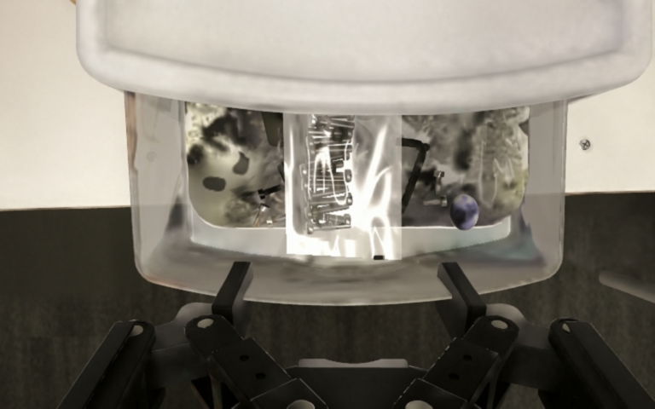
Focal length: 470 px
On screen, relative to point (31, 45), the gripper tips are lower.
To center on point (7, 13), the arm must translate left.
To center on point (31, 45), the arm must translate left.
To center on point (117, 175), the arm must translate left.
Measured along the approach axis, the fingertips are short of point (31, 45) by 15.7 centimetres.
